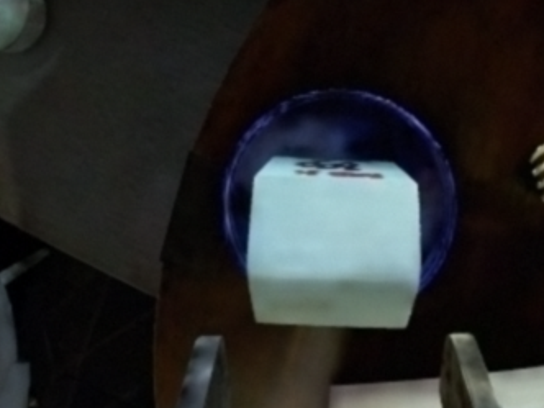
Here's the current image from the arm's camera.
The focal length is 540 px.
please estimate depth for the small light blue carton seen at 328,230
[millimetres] The small light blue carton seen at 328,230 sits about 160 mm away.
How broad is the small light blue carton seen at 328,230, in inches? I'd put it at 2.0 in.
